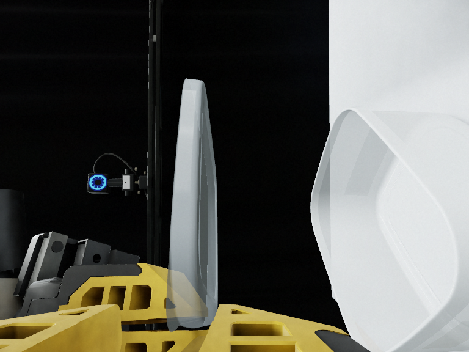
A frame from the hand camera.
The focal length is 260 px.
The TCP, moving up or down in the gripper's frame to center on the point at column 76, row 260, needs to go 2.2 cm down.
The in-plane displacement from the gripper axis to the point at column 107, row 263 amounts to 6.7 cm left and 2.8 cm down.
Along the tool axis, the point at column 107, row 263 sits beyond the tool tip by 9.7 cm.
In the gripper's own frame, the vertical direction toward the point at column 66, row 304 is down.
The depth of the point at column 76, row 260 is 16.7 cm.
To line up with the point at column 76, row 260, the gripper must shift left.
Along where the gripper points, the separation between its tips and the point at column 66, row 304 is 4.5 cm.
